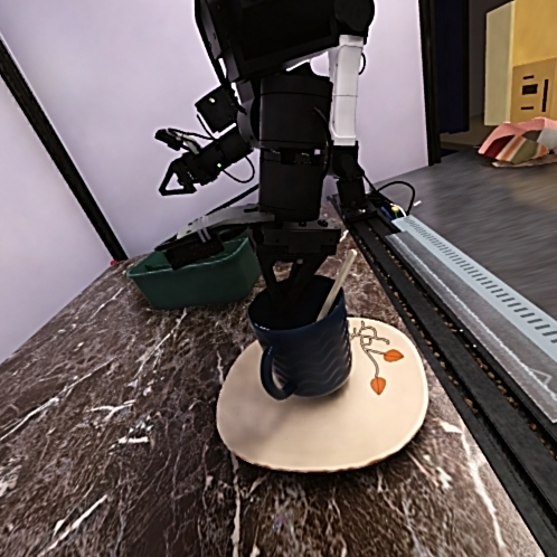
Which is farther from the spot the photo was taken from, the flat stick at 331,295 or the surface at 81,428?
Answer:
surface at 81,428
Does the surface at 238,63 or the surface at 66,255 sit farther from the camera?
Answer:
surface at 66,255
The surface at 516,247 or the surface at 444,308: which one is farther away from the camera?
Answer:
surface at 516,247
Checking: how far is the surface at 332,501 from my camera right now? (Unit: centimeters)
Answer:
22.3
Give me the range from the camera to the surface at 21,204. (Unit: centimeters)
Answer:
74.0
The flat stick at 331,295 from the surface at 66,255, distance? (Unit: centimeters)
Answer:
84.1
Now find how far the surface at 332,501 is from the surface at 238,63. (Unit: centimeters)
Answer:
31.7
